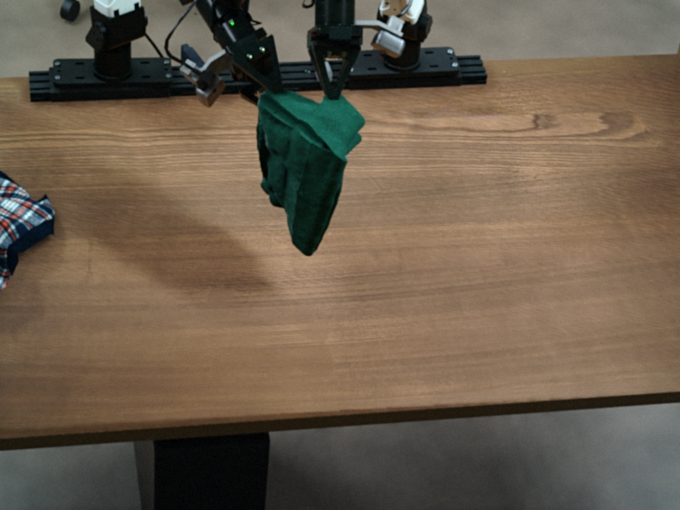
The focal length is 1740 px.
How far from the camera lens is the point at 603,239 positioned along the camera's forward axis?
2.77m

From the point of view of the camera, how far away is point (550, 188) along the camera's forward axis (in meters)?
2.86

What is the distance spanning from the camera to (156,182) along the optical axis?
9.156ft

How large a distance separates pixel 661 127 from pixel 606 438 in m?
0.74

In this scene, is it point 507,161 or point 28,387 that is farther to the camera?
point 507,161

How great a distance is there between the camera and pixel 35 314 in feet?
8.37

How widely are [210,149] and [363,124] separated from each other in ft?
1.54

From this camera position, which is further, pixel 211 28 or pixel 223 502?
pixel 223 502

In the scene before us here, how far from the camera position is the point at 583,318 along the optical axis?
2.64 m

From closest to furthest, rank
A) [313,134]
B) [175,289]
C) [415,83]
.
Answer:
[313,134]
[175,289]
[415,83]

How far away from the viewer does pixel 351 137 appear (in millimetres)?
2449

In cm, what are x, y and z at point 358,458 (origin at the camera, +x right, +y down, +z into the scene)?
(3.5, 39.5, 336.9)

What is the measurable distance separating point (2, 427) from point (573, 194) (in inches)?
40.24

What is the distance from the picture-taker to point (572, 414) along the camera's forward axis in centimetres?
349.9

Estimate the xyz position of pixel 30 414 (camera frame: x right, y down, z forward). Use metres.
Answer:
(-0.429, 0.222, 2.409)

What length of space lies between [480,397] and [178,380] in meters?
0.43

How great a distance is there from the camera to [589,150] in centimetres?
293.8
